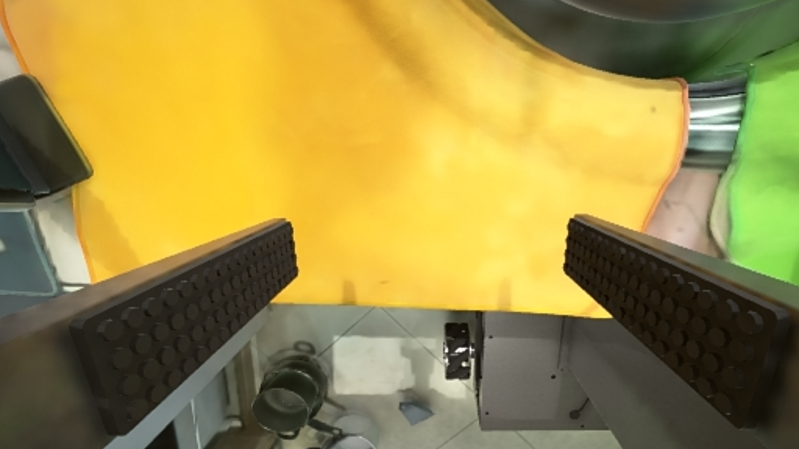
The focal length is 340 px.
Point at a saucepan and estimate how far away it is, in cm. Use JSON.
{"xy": [319, 378], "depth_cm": 117.9}
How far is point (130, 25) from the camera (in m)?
0.176
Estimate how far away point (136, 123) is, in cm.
19.0
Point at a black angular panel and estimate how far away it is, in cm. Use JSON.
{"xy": [31, 147], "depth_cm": 19.1}
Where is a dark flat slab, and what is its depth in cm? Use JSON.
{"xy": [0, 197], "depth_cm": 17.1}
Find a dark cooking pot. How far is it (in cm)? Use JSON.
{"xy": [291, 410], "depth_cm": 119.1}
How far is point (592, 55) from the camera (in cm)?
31.4
